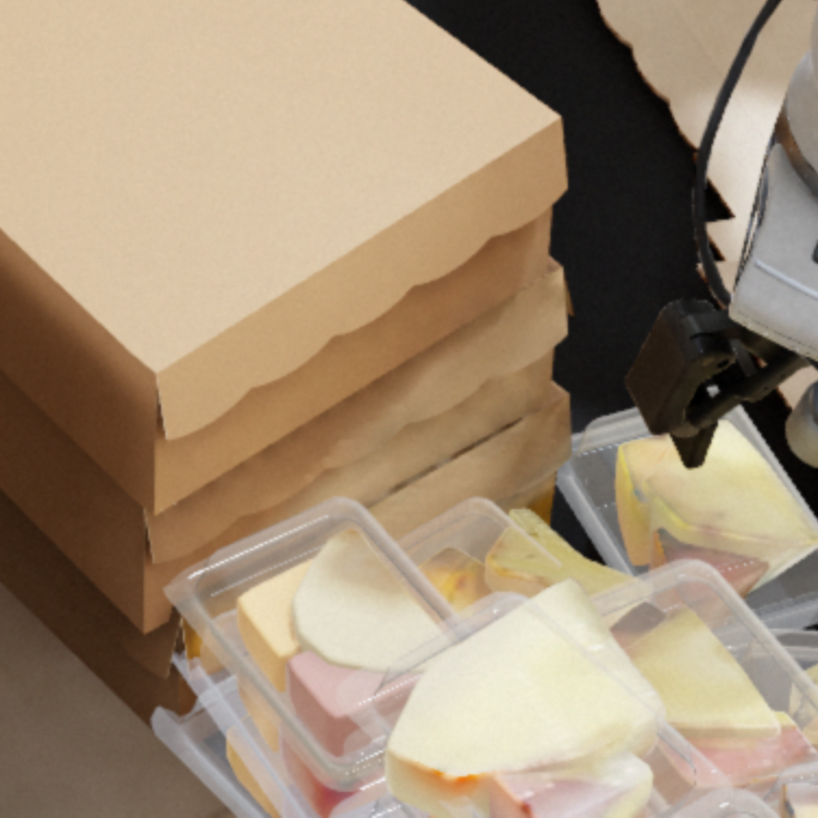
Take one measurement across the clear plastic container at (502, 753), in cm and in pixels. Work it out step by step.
Physical size ≈ 10.2 cm
Edge pixels: (413, 805), (641, 673)
Size in pixels = √((641 − 413)² + (805 − 673)²) = 263 px
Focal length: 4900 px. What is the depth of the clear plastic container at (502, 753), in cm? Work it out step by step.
Depth = focal length × physical size / size in pixels = 4900 × 10.2 / 263 = 190.0 cm
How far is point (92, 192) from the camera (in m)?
1.915
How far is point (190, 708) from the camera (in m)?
2.014
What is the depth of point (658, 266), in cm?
225.4
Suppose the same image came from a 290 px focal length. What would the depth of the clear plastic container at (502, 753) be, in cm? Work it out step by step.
Depth = focal length × physical size / size in pixels = 290 × 10.2 / 263 = 11.2 cm
